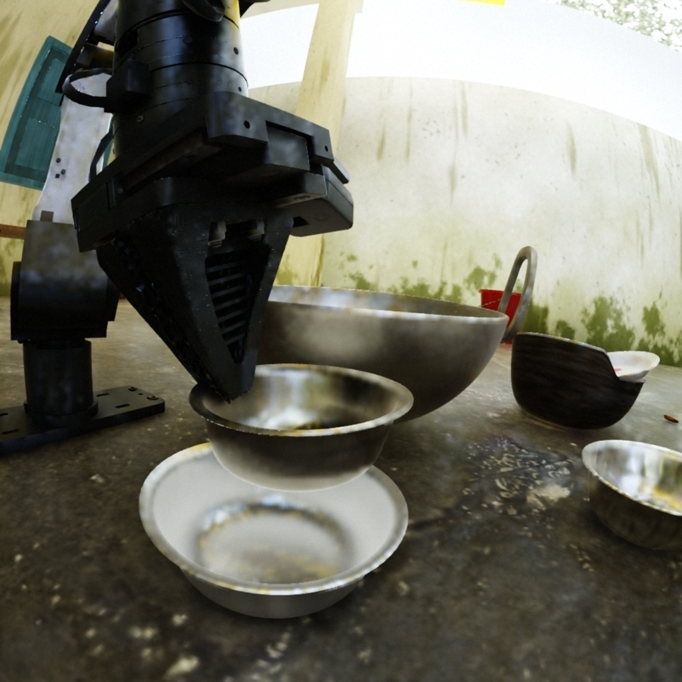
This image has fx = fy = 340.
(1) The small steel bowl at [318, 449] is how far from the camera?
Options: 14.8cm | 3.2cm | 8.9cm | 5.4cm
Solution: 8.9cm
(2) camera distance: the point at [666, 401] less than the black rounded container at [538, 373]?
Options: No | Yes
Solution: No
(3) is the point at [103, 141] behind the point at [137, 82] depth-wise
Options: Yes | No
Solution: Yes
